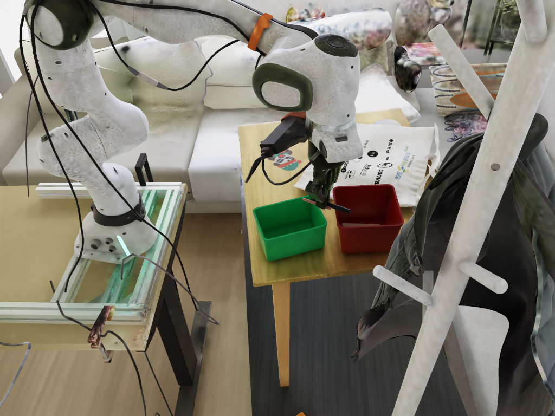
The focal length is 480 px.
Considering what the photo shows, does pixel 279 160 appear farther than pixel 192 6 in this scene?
Yes

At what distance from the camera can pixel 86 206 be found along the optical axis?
151.8 cm

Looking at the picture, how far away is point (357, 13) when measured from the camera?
244.0 cm

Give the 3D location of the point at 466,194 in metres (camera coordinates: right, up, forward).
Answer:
(0.222, 0.016, 0.559)

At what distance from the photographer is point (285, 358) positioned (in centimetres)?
126.3

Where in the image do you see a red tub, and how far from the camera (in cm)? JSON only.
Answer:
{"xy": [378, 210], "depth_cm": 109.6}

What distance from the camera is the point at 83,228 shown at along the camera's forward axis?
125.9 cm

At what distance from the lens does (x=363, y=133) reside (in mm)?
1348

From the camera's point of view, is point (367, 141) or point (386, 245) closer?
point (386, 245)

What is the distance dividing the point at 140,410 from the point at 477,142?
1.62 meters

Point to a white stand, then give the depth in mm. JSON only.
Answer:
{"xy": [456, 274], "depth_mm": 629}

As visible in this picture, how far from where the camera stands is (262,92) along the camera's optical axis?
803mm

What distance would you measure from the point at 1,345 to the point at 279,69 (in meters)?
0.96

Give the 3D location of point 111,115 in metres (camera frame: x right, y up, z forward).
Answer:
(-0.361, 0.202, 1.035)

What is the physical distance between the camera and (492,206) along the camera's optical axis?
1.796ft

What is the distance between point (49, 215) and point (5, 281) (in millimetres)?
266

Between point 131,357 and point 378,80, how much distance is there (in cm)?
178.5

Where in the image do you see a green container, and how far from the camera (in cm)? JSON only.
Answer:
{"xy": [284, 231], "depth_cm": 109.6}

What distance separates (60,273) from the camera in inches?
51.68

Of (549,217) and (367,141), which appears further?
(367,141)
